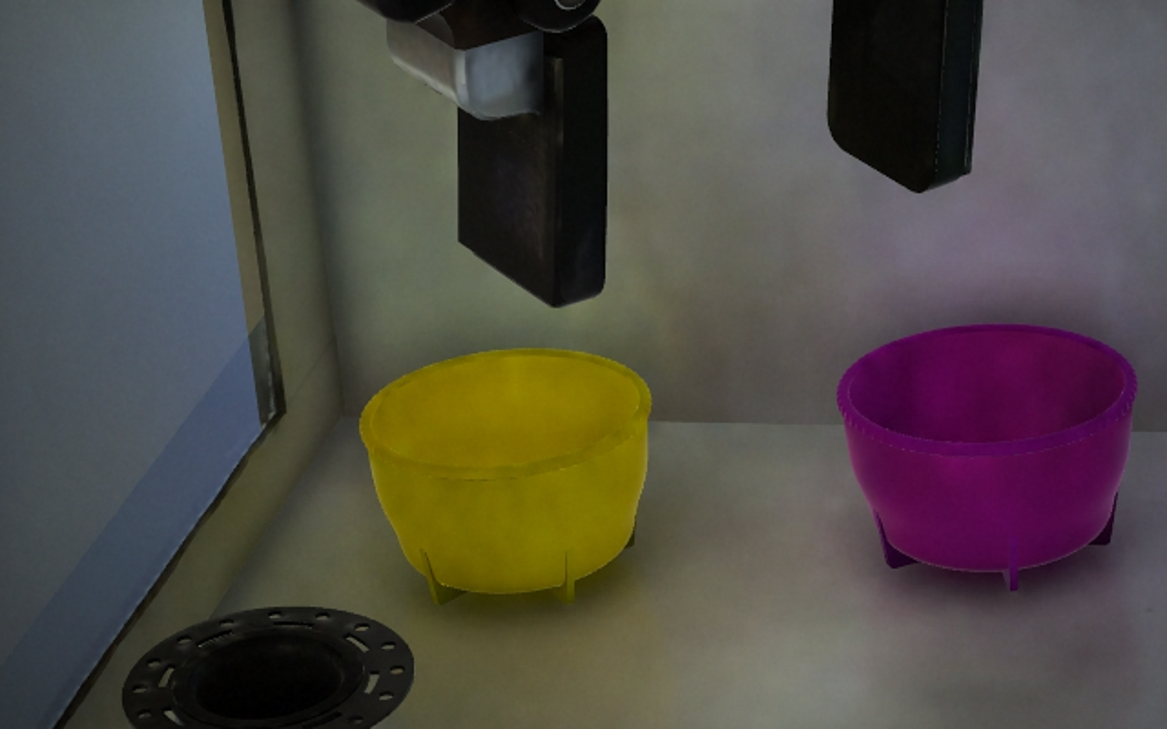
Looking at the picture, what's the actual width of the purple container @ (1031, 443)?
a) 2.3 cm
b) 5.5 cm
c) 1.5 cm
d) 3.6 cm
b)

How wide do my fingers need to spread to hold the yellow cup @ (469, 460)?
a) 11.0 cm
b) 5.4 cm
c) 22.4 cm
d) 45.4 cm
b)

Which is the far one, the black candlestick holder or the purple container @ (1031, 443)?
a) the black candlestick holder
b) the purple container
b)

